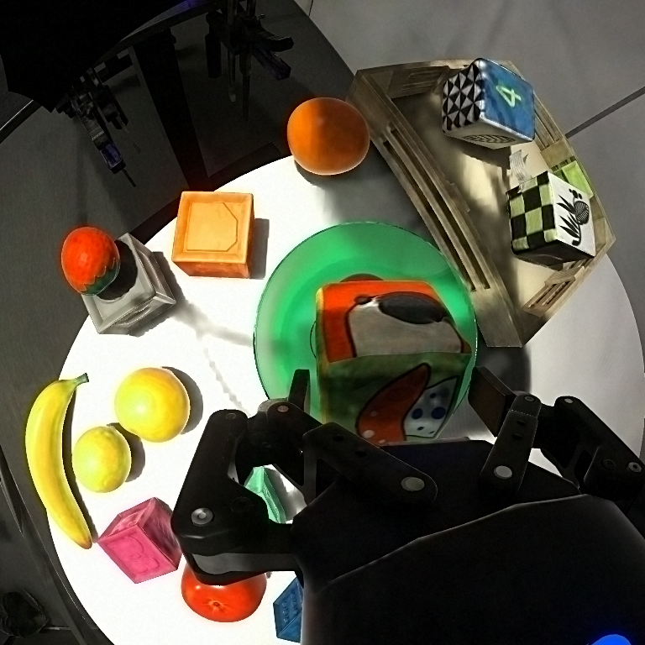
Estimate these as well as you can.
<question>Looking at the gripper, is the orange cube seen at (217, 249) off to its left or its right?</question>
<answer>left</answer>
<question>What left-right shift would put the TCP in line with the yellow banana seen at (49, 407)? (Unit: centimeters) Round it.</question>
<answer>left: 27</answer>
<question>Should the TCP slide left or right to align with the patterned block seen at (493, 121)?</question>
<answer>right</answer>
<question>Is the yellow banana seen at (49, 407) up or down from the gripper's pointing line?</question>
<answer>down</answer>
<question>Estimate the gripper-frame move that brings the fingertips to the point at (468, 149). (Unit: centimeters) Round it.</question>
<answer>right: 13 / up: 19 / forward: 20</answer>
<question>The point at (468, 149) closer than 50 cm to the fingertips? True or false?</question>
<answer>True.</answer>
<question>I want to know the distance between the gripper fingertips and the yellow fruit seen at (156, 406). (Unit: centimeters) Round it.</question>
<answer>16</answer>
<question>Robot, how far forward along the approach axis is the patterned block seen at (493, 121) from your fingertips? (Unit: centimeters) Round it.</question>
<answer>12</answer>
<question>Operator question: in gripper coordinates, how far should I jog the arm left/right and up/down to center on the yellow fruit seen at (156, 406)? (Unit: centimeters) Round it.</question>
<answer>left: 15 / down: 4</answer>
